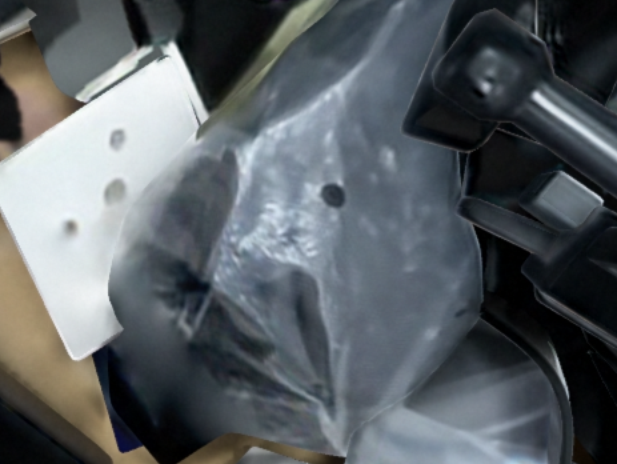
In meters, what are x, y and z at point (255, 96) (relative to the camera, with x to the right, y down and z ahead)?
(-0.013, -0.028, 0.120)

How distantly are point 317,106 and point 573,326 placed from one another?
0.085m

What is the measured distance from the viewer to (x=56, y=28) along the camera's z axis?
0.121 metres

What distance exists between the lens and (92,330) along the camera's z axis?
0.119 meters

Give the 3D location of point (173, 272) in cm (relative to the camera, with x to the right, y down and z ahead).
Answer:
(-3.1, 0.9, 11.6)

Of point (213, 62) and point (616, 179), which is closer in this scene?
point (616, 179)

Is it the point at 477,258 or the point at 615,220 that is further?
the point at 477,258

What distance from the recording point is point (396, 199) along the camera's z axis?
112mm

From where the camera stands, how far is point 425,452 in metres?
0.125

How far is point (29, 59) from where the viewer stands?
0.142 m

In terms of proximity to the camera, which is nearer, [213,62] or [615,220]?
[615,220]

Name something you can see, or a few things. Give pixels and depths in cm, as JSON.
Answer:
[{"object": "translucent pouch", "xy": [475, 411], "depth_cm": 12.8}, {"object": "white plate", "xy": [151, 116], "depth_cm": 12.3}]

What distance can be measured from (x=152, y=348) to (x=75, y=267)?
0.089 ft

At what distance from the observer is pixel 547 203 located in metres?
0.103

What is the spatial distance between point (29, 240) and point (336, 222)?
0.071 meters

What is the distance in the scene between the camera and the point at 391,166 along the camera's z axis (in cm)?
11.1

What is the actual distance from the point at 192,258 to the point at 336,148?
37 mm

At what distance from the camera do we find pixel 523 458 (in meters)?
0.127
